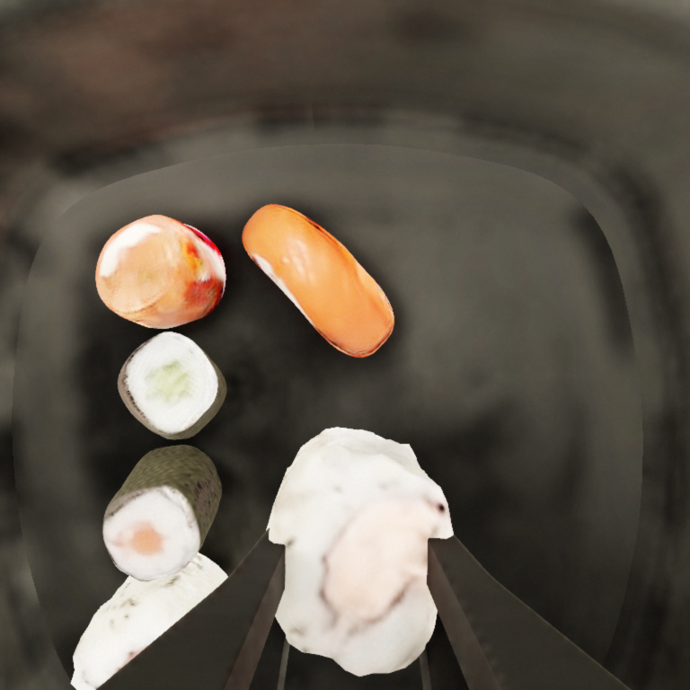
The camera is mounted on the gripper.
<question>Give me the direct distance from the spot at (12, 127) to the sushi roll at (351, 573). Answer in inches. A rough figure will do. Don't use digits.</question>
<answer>seven inches</answer>
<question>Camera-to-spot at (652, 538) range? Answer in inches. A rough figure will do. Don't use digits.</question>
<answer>seven inches</answer>
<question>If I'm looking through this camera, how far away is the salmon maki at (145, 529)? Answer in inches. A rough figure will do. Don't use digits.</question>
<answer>six inches</answer>
